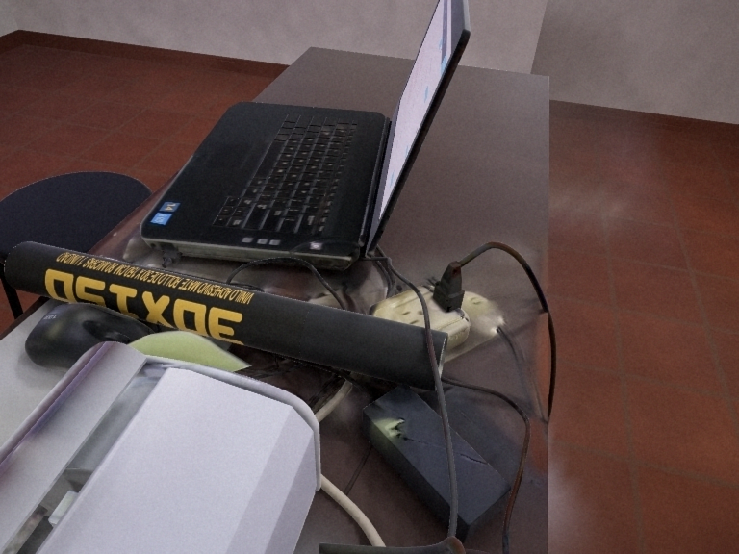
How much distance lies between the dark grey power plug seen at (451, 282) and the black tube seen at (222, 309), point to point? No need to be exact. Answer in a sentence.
That's roughly 0.20 meters.
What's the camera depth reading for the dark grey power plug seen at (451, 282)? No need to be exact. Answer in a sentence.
The depth is 0.48 meters.
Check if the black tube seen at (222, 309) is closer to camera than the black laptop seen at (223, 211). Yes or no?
Yes
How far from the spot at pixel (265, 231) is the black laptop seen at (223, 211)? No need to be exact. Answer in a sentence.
The distance is about 0.06 meters.
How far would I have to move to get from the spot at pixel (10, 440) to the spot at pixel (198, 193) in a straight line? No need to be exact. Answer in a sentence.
The distance is about 0.41 meters.
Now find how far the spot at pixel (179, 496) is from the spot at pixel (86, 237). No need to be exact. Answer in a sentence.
That's roughly 0.96 meters.
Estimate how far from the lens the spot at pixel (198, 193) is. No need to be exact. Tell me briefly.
0.63 meters, roughly.
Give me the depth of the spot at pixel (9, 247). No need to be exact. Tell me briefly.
1.04 meters, roughly.
